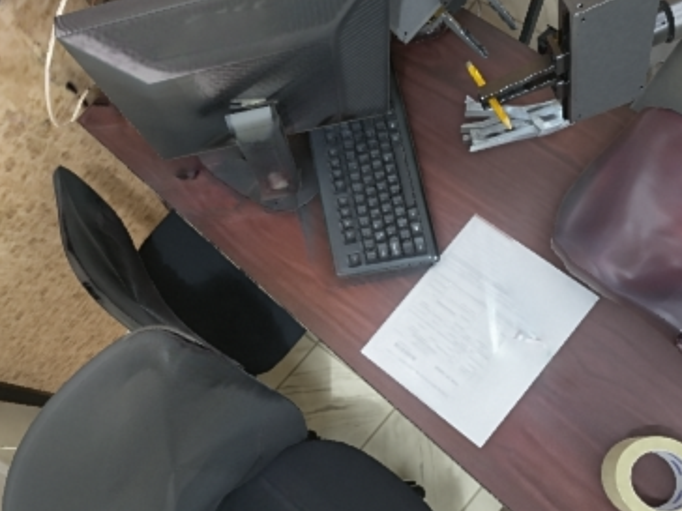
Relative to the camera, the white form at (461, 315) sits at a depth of 84.6 cm.
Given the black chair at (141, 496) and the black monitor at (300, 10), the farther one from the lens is the black chair.
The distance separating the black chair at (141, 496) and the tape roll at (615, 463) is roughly 69.6 cm.
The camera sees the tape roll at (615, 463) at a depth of 72.7 cm.
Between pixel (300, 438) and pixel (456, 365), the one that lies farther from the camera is pixel (300, 438).
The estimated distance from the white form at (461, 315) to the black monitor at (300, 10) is 47.3 cm.
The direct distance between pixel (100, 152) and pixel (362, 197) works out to 60.0 cm.
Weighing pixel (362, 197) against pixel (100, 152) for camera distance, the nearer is pixel (362, 197).
